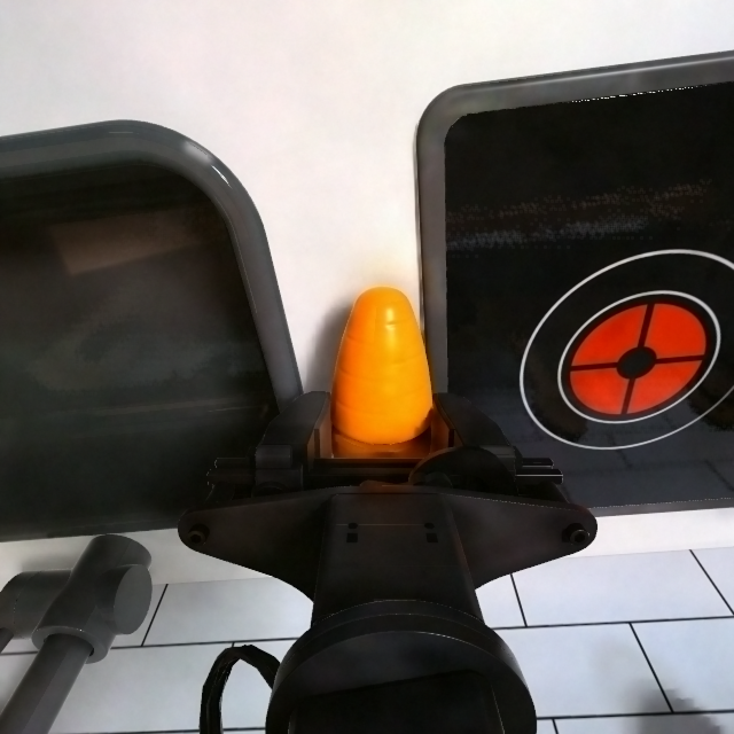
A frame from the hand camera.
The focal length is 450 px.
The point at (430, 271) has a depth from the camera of 15.7 cm.
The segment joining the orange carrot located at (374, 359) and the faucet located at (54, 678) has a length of 19.5 cm.
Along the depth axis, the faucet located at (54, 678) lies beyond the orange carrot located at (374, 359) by 5.0 cm.
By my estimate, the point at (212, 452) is 25.1 cm from the camera.
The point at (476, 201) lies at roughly 14.5 cm from the camera.
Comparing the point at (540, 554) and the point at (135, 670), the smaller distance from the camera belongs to the point at (540, 554).
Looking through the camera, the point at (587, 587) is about 23.3 cm away.
